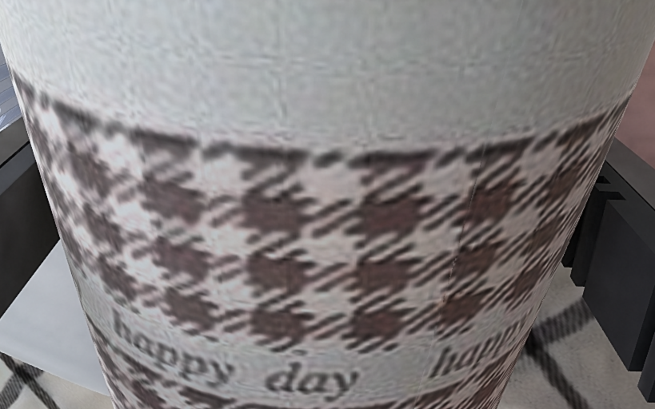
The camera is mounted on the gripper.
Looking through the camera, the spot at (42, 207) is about 7.2 cm away.
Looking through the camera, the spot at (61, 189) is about 5.7 cm away.
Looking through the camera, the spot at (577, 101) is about 4.9 cm away.
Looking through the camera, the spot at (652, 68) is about 11.2 cm away.
